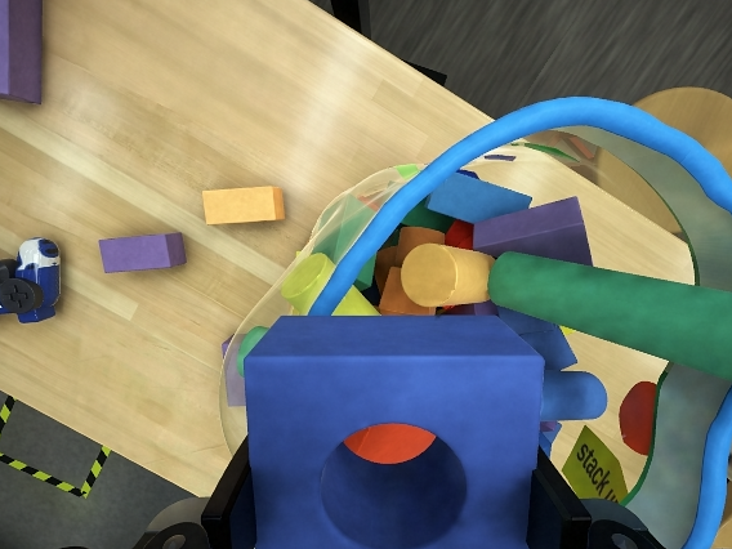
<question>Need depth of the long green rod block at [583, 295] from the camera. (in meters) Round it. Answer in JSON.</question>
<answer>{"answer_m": 0.20}</answer>
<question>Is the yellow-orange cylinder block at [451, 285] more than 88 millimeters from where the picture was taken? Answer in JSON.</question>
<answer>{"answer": true}</answer>
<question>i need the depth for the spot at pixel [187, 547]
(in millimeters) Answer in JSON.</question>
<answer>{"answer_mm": 73}</answer>
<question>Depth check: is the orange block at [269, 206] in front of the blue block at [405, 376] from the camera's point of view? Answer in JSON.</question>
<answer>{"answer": false}</answer>
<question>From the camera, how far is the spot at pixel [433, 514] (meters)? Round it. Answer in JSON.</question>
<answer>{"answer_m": 0.11}</answer>
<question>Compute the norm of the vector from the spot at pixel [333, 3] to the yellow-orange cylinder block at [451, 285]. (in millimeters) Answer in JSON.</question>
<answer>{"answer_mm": 908}</answer>
